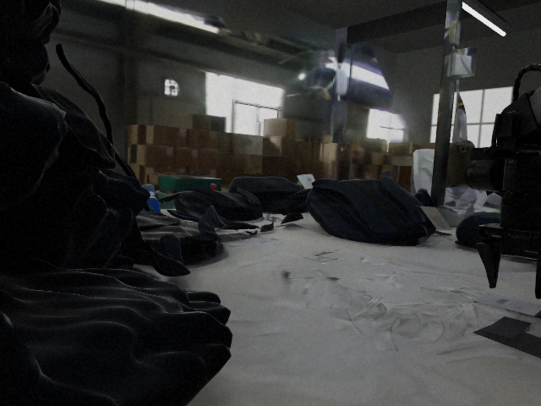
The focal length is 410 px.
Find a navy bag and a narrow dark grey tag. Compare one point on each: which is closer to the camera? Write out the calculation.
Navy bag: pixel (327, 204), depth ≈ 143.1 cm
Narrow dark grey tag: pixel (514, 328), depth ≈ 60.5 cm
Compare the depths: 60.5 < 143.1
Closer to the camera: narrow dark grey tag
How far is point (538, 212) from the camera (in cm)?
58.4
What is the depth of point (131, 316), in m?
0.268
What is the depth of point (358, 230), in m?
1.280
